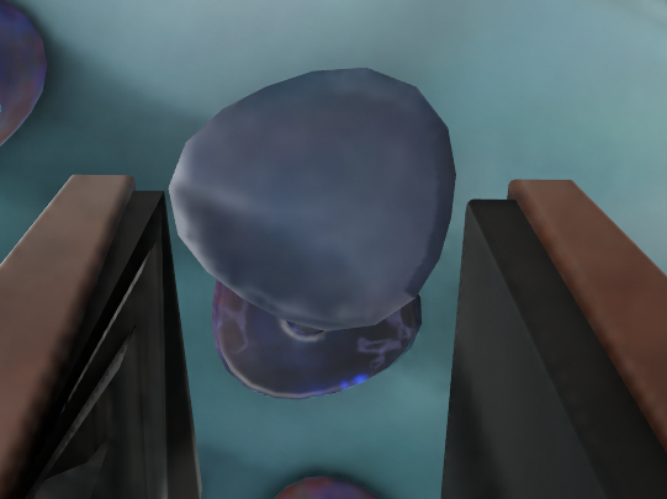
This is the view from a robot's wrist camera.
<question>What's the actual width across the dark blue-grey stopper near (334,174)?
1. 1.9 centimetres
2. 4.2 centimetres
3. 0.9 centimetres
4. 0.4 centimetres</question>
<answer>1.</answer>
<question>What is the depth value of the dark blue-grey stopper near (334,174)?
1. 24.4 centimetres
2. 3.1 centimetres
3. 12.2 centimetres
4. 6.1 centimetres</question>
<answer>4.</answer>
